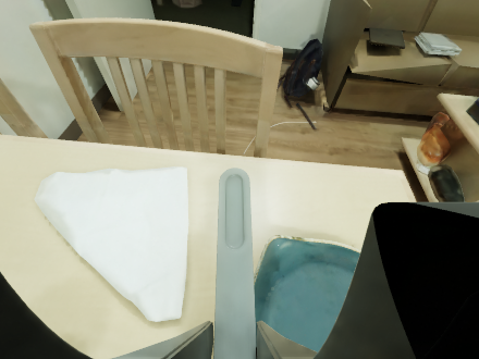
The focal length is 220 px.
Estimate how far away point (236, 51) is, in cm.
42.0
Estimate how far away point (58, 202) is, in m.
0.29
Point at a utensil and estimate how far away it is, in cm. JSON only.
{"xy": [236, 256], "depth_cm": 11.4}
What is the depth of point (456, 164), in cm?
115.7
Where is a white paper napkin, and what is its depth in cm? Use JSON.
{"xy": [146, 260], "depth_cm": 25.1}
